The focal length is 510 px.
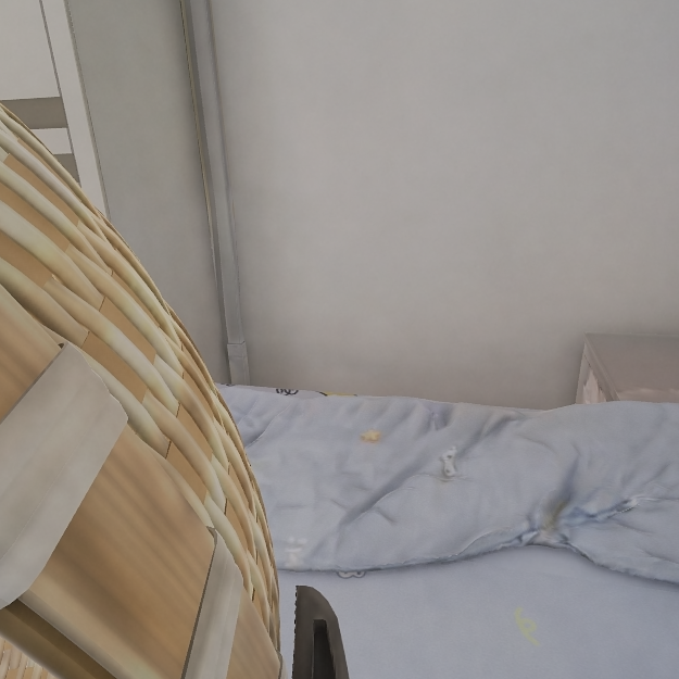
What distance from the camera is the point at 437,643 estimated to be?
24.70 inches

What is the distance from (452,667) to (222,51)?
1.604 meters

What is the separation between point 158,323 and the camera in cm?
6.7

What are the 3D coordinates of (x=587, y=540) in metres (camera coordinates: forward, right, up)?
(0.742, 0.358, -0.290)

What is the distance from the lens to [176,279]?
5.079ft

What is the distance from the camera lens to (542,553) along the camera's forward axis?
0.756 meters

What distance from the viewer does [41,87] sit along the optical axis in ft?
3.786

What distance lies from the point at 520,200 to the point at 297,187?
2.200 ft

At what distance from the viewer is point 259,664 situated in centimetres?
6.1

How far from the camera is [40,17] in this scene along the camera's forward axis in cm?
109.7

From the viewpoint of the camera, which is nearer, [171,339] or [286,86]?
[171,339]

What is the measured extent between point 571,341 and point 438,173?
0.659 metres

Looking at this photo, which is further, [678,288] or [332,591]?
[678,288]

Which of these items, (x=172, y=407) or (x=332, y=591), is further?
(x=332, y=591)

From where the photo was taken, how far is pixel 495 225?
1518mm

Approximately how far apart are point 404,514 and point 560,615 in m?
0.251

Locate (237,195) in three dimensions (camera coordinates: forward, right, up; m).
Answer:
(1.665, -0.330, 0.466)
